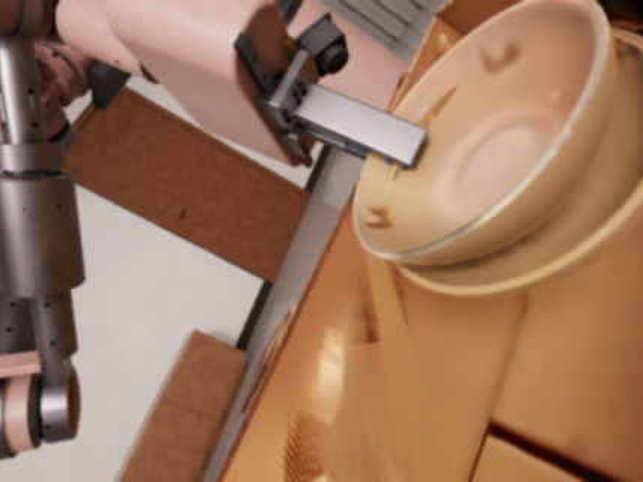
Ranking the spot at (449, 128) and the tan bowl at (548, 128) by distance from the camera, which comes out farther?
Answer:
the spot at (449, 128)
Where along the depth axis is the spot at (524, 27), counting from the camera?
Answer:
205 mm
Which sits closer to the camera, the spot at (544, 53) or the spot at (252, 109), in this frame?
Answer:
the spot at (544, 53)
